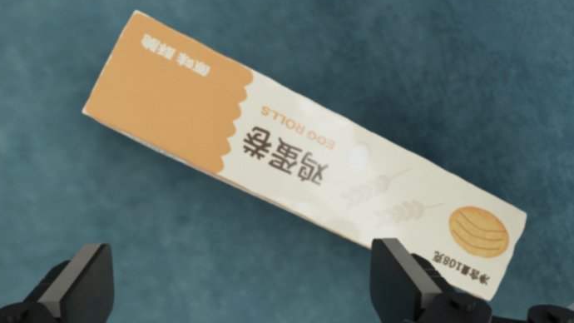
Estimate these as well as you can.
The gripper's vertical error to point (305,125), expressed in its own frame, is 33 mm up.
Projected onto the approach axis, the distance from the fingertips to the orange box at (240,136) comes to 73 mm.
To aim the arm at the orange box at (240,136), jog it 1 mm left and 29 mm up.
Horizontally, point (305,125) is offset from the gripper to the right.
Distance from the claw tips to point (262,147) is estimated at 78 mm.
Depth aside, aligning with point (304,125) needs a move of 30 mm right and 33 mm up.
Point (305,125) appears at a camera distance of 226 mm.
